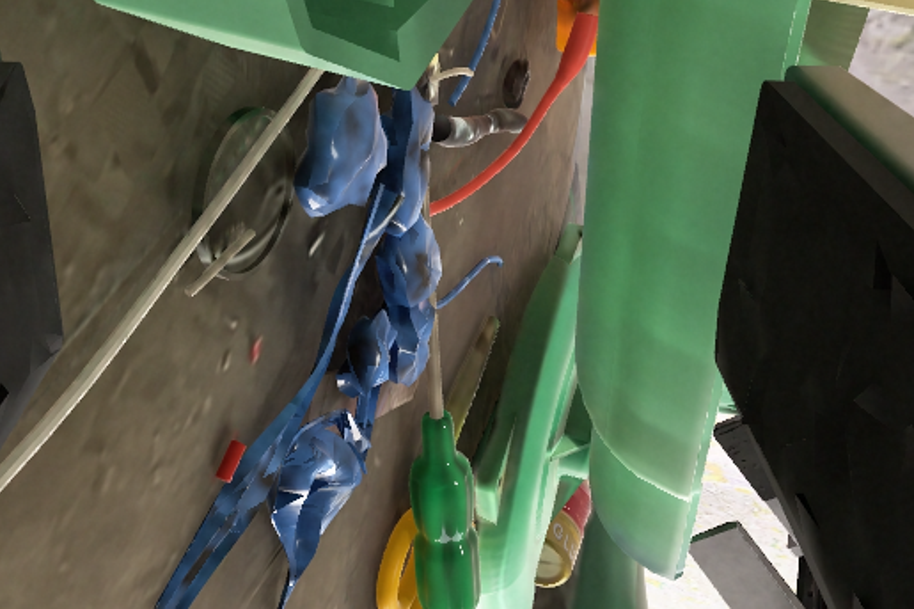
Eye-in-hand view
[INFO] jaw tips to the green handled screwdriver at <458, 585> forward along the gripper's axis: 7.3 in.
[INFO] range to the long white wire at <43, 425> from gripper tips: 4.0 in.
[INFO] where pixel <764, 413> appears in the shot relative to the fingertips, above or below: Below.
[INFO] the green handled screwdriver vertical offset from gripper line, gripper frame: Down: 8.6 in.
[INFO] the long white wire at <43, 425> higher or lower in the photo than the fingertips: Lower.
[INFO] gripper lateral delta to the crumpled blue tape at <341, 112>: Left: 0.6 in.
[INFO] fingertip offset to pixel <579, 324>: Right: 0.9 in, down: 1.5 in, forward: 1.9 in.
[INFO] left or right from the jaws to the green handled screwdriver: Right.
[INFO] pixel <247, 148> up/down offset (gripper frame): Down: 1.6 in.
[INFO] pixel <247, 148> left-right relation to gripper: Left.
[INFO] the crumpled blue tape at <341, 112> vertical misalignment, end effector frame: Down: 1.5 in.
